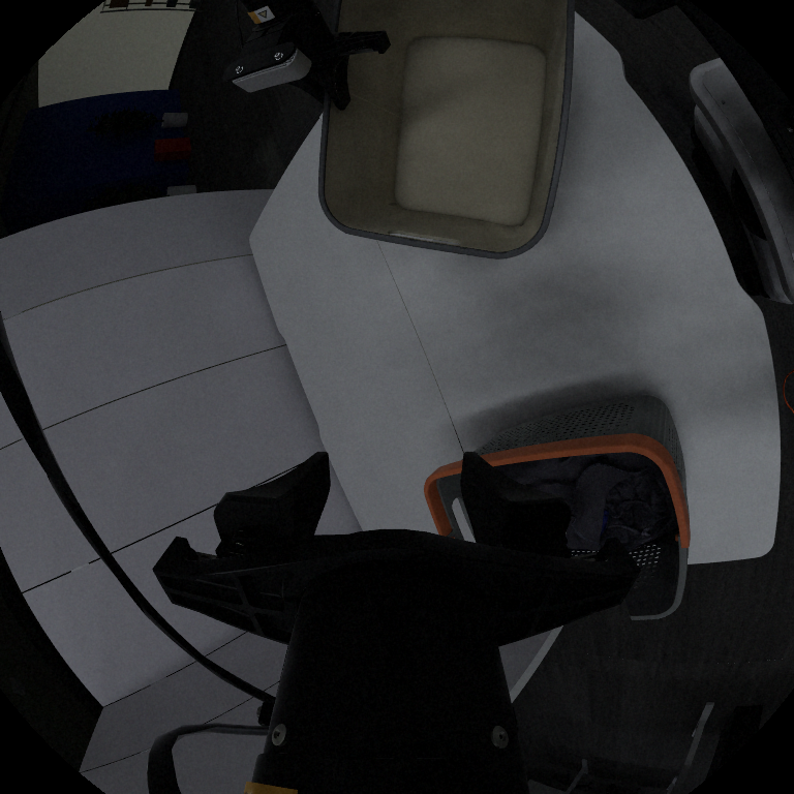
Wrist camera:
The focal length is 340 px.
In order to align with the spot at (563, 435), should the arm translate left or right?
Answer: Right, as far as I can tell.
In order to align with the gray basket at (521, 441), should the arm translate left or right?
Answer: Right, as far as I can tell.
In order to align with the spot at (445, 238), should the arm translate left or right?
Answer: Right, as far as I can tell.
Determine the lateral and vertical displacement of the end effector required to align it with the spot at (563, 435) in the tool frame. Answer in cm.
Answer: The alignment correction needed for the spot at (563, 435) in the gripper's own frame is 21 centimeters right and 8 centimeters down.
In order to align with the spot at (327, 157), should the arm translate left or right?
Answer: Left, as far as I can tell.
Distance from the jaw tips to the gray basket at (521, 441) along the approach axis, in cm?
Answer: 25 centimeters forward.
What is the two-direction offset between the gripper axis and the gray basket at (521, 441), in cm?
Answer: The gripper should go 17 centimeters right and 11 centimeters down.
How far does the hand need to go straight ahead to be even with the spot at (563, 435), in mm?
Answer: Still 201 millimeters.
